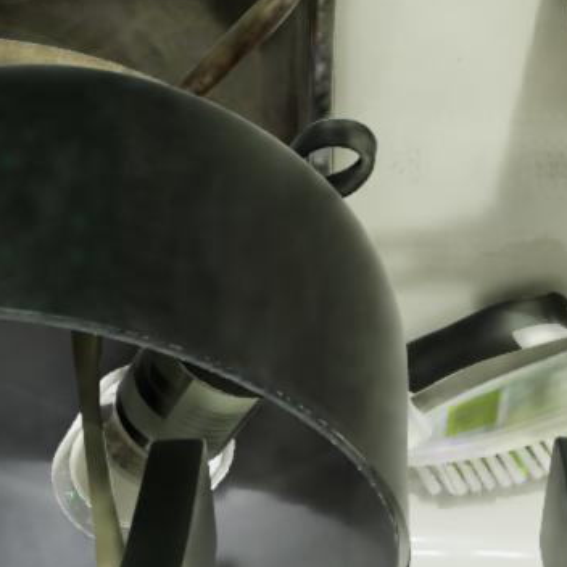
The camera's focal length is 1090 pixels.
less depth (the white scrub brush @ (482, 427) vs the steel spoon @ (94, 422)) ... steel spoon
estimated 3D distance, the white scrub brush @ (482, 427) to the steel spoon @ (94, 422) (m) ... 0.166
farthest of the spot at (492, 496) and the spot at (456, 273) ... spot at (492, 496)
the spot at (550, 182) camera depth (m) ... 0.342
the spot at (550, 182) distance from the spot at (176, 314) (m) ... 0.180
